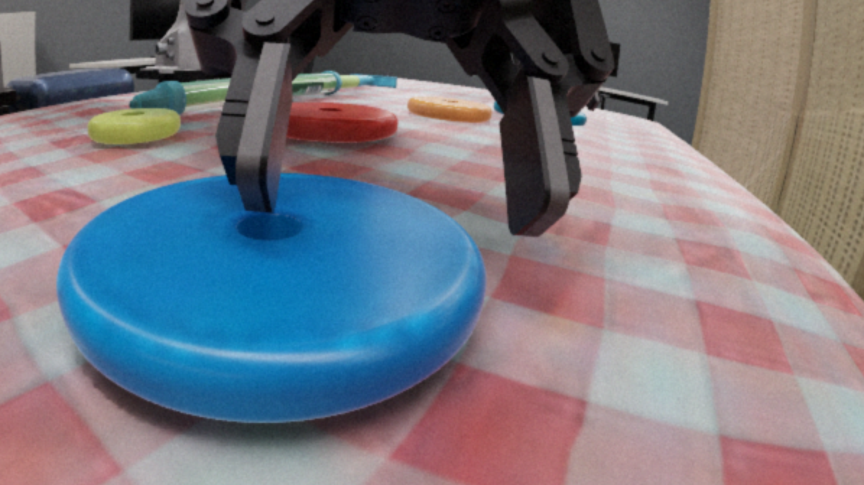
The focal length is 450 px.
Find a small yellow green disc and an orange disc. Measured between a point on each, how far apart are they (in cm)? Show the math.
Small yellow green disc: at (129, 121), depth ≈ 24.7 cm
Orange disc: at (460, 111), depth ≈ 40.5 cm
Gap in the image plane ≈ 23.5 cm
Depth gap = 40.5 - 24.7 = 15.8 cm
Distance = √(gap in the image plane² + depth gap²) = √(23.5² + 15.8²) = 28.3 cm
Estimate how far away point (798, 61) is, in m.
0.699
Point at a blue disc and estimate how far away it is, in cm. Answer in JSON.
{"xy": [191, 306], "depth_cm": 7.3}
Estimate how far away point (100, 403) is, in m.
0.068
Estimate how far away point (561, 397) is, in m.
0.080
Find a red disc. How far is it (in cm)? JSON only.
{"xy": [308, 116], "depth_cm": 28.2}
